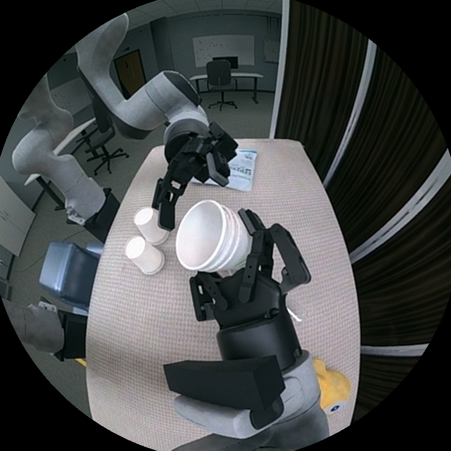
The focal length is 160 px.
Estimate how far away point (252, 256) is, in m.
0.145
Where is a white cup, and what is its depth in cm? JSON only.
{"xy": [201, 248], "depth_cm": 19.8}
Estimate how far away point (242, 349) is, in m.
0.098
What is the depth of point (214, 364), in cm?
8.1
